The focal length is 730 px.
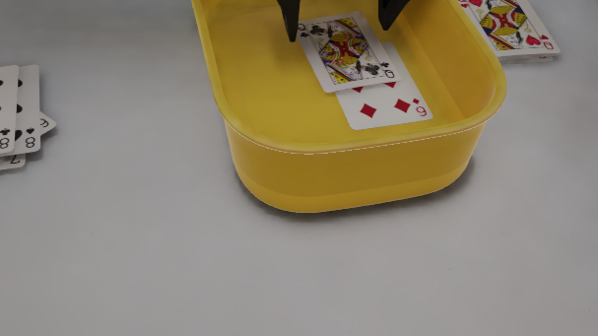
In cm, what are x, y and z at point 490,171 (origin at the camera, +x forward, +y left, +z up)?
(43.5, -11.4, -0.2)

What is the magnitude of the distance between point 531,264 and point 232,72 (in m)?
0.229

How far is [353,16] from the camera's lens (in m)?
0.534

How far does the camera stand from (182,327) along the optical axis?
0.355 meters

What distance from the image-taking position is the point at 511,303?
0.369 metres

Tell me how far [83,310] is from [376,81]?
0.775 ft

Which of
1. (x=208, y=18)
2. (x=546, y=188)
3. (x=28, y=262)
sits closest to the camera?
(x=28, y=262)

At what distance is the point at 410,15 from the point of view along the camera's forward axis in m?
0.503

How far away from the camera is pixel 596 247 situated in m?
0.396

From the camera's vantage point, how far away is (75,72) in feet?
1.616

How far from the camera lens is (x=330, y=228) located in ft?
1.318

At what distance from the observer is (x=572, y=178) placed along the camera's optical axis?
0.432 meters

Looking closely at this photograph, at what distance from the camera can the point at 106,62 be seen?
1.643ft

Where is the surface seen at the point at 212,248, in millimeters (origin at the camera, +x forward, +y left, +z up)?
(390, 46, -43)

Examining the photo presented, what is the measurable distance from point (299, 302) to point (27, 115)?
0.211m

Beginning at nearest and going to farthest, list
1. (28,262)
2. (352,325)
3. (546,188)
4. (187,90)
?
1. (352,325)
2. (28,262)
3. (546,188)
4. (187,90)

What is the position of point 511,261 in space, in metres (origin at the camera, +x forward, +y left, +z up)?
(0.388, -0.113, -0.050)

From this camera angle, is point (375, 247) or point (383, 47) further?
point (383, 47)

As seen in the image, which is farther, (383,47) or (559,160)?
(383,47)

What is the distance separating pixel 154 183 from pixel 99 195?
3.1cm

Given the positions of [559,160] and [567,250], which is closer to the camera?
[567,250]

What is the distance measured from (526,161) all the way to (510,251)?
0.241ft

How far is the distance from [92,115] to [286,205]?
15.0cm
